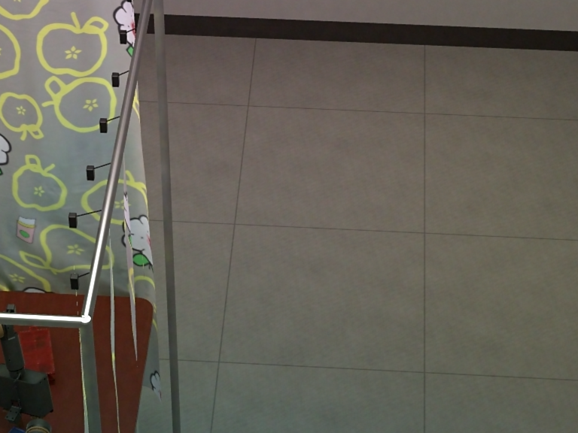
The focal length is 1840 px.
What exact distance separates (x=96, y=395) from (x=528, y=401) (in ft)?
7.639

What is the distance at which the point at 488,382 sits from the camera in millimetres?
5323

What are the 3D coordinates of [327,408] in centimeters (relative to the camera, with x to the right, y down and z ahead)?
(11.1, 54.9, 523.8)

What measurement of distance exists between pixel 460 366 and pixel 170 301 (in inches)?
45.42

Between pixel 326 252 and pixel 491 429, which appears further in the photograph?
pixel 326 252

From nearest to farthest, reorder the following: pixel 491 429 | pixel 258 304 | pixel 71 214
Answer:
pixel 71 214 → pixel 491 429 → pixel 258 304

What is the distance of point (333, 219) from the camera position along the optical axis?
583.2 cm

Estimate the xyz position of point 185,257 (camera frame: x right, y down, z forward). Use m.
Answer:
(-0.321, 0.127, 5.695)

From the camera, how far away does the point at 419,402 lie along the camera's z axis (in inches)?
207.10

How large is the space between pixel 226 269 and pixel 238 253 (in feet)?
0.266

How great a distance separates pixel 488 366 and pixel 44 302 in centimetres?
148.8

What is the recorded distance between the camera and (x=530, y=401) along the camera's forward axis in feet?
17.286

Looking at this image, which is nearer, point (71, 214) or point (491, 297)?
point (71, 214)

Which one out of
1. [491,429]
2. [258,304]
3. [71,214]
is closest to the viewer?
[71,214]

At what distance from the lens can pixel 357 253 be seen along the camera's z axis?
571.7 cm

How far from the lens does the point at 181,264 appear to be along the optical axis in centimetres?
567.2

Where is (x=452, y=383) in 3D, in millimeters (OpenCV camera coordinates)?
(473, 484, 5316)

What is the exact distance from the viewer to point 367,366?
5.362 m

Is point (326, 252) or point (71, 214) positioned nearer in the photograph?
point (71, 214)

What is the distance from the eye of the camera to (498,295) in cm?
559.0

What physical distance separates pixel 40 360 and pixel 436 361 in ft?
4.891

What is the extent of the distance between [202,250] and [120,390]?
1472 mm

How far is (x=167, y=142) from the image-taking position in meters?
4.223
